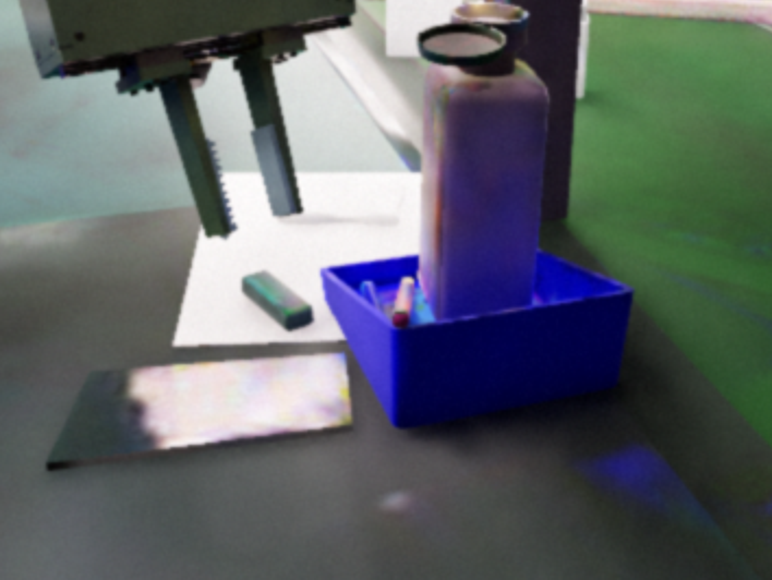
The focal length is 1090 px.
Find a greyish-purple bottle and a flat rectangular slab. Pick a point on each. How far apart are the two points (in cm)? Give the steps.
Greyish-purple bottle: pixel (487, 168), depth ≈ 49.2 cm
Flat rectangular slab: pixel (134, 406), depth ≈ 46.5 cm
Gap across the image ≈ 18.1 cm
Depth gap = 49.2 - 46.5 = 2.7 cm
Total distance = sqrt(gap across the image^2 + depth gap^2) = sqrt(18.1^2 + 2.7^2) = 18.3 cm
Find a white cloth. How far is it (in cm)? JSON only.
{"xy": [367, 195], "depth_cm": 66.0}
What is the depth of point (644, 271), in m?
0.597
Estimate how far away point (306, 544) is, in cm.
39.7
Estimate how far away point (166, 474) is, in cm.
43.1
